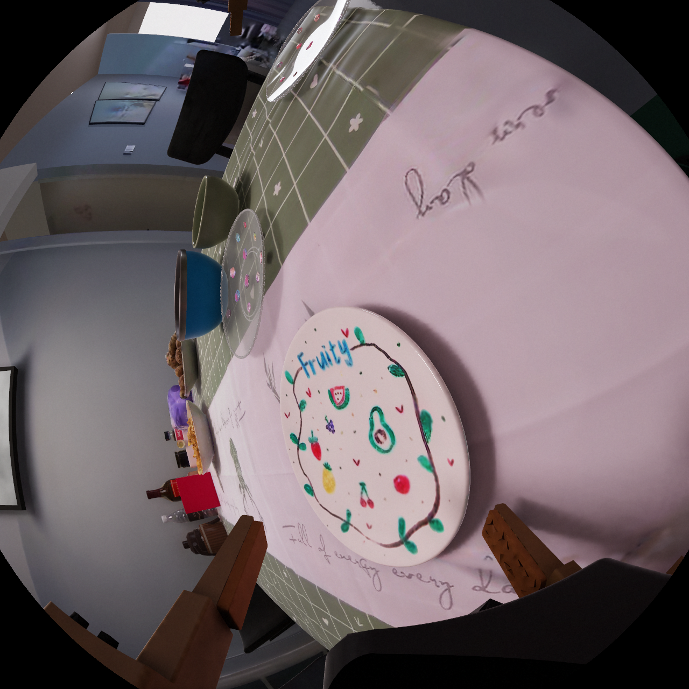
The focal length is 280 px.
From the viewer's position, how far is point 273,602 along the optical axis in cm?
48.1

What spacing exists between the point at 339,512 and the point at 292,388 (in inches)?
3.39

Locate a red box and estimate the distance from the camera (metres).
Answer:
(204, 489), 0.682 metres

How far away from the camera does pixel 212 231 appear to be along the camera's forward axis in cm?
26.7

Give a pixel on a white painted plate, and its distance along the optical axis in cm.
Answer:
(355, 437), 13.8 cm

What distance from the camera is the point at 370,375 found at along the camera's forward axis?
0.124m

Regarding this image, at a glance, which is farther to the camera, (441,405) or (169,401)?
(169,401)

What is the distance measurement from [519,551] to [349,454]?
0.103 meters

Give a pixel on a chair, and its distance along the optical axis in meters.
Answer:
(196, 136), 0.618 meters

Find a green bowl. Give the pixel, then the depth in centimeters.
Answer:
(212, 218), 25.6 centimeters

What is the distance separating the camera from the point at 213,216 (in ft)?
0.836

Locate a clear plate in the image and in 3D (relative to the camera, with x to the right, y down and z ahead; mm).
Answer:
(303,43), at (-43, -313, 161)

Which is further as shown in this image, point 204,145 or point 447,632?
point 204,145

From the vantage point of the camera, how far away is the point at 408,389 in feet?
0.341

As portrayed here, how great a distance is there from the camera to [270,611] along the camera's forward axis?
1.459 feet

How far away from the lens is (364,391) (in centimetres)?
12.9

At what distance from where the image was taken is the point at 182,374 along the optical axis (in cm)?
63.1

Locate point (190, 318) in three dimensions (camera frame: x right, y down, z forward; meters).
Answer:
(-0.182, -0.030, 0.291)

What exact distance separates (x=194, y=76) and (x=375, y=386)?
3.032 ft

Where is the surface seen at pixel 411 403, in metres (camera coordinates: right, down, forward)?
(0.026, 0.023, 0.104)

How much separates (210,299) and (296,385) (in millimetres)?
198

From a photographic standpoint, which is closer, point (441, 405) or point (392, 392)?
point (441, 405)
